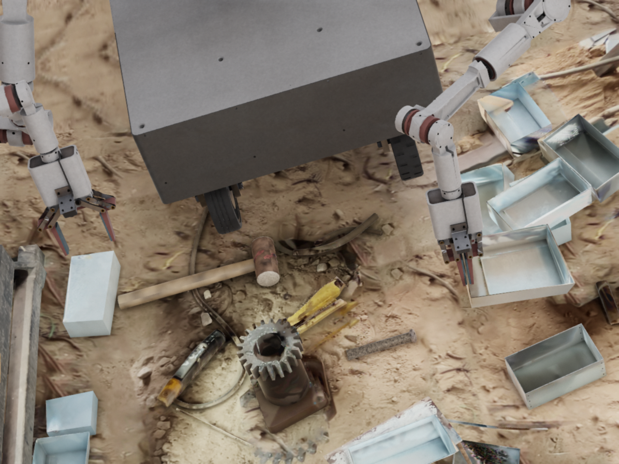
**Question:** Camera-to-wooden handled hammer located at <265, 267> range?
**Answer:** Looking through the camera, the wooden handled hammer located at <265, 267> is about 3.54 metres away.

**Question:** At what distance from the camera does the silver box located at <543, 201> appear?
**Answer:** From where the picture was taken, the silver box located at <543, 201> is about 3.49 metres away.

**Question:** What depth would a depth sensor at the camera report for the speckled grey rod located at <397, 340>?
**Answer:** The estimated depth of the speckled grey rod located at <397, 340> from the camera is 3.40 metres.

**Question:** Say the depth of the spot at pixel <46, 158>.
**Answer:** Seen from the camera, the spot at pixel <46, 158> lies at a depth of 3.16 metres.

